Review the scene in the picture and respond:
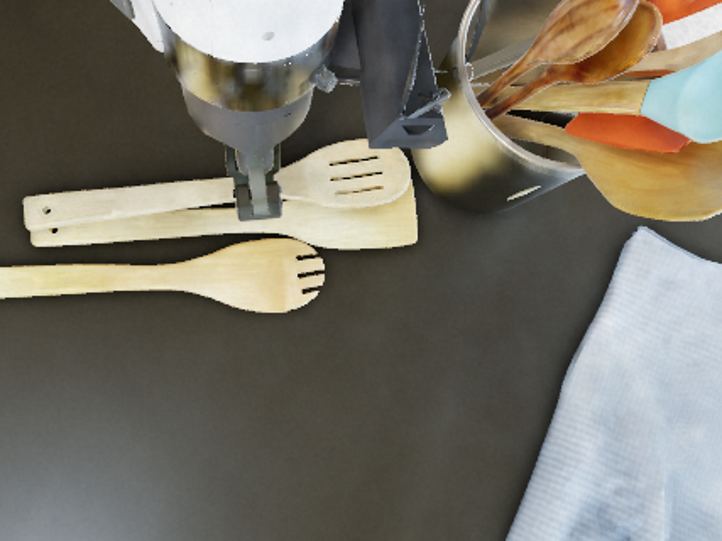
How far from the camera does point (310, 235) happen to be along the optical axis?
53.5cm

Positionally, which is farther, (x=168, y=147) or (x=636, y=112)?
(x=168, y=147)

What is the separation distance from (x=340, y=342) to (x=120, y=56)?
292mm

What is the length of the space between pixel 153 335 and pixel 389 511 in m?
0.230

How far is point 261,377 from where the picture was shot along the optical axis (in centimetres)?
52.1

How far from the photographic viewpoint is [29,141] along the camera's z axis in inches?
20.19

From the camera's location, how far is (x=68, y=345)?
19.58 inches

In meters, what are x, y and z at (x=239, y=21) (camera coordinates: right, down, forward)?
(-0.049, -0.100, 0.266)

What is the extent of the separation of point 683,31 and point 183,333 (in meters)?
1.474

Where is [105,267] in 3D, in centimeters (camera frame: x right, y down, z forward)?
(-19.4, -0.2, 50.0)

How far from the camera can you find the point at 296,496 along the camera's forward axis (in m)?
0.513

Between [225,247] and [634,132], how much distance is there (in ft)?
1.006

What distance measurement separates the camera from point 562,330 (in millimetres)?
573

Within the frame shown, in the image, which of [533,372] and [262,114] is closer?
[262,114]

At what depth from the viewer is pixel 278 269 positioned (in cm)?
52.9

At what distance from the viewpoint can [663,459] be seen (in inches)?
21.90

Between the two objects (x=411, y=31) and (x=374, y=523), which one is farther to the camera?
(x=374, y=523)
